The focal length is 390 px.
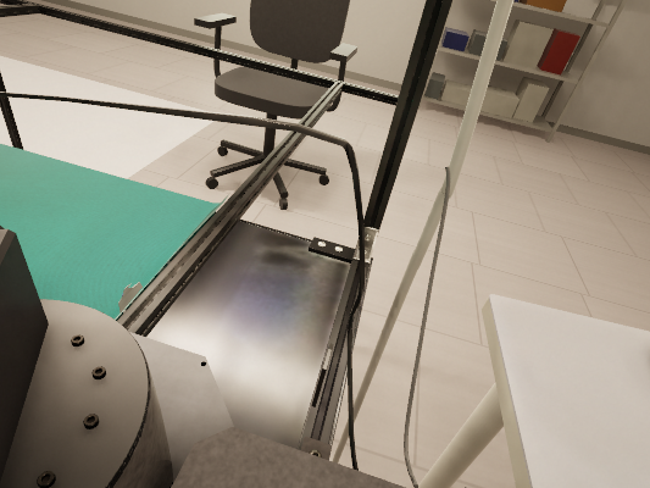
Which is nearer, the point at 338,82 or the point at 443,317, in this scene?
the point at 338,82

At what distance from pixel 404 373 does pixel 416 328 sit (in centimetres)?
21.2

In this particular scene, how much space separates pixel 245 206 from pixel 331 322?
20.1 cm

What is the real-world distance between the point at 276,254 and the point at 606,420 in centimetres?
36.1

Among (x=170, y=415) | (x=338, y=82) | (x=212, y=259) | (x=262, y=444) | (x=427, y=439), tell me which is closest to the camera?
(x=262, y=444)

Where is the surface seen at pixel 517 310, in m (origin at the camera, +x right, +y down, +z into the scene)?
(0.229, 0.079, 0.465)

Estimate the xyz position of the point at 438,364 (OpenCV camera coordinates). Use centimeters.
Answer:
(37.6, 39.8, 129.8)

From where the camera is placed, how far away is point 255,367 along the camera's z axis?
1.065 feet

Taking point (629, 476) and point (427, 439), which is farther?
point (427, 439)

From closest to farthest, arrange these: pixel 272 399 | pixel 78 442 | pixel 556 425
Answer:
pixel 78 442
pixel 272 399
pixel 556 425

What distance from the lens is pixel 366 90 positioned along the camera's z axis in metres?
0.989

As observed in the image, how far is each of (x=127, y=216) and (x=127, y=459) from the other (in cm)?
35.3

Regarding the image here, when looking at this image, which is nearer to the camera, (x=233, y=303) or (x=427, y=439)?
(x=233, y=303)

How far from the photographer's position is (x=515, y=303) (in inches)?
18.71

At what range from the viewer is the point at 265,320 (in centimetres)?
36.7

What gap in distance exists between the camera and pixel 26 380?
0.161 metres

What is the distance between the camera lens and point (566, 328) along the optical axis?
0.455 metres

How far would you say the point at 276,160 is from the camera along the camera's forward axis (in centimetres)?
58.6

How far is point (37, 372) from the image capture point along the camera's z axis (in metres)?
0.169

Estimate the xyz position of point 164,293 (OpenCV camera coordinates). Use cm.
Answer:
(-14.1, 4.3, 34.4)

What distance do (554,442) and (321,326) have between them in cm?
22.3

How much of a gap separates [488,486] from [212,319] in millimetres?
1006

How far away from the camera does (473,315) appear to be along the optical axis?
1.518 meters
